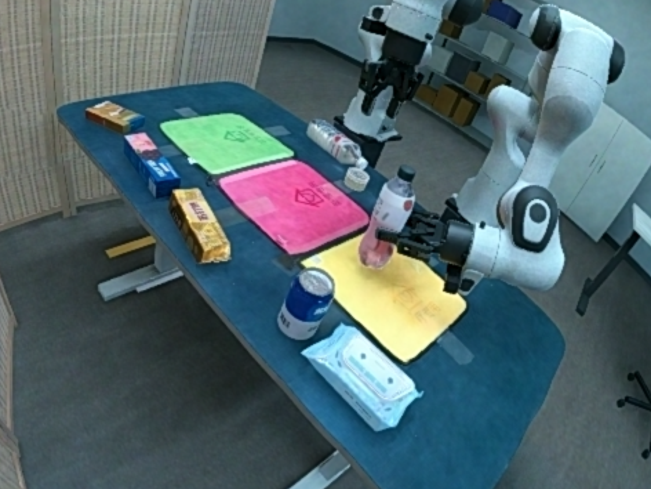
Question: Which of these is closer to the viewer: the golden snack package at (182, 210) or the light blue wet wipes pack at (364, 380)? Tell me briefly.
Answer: Looks like the light blue wet wipes pack.

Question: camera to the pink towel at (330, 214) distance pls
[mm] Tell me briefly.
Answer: Roughly 926 mm from the viewpoint.

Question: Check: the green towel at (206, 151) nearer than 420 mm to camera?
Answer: no

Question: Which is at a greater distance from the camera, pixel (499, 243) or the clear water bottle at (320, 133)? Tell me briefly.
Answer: The clear water bottle at (320, 133) is more distant.

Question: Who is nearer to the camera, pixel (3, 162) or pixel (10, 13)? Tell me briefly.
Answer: Pixel (10, 13), I think.

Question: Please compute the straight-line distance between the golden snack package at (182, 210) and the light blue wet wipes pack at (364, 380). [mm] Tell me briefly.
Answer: roughly 436 mm

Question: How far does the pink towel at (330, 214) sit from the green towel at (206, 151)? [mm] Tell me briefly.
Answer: Straight line: 352 mm.

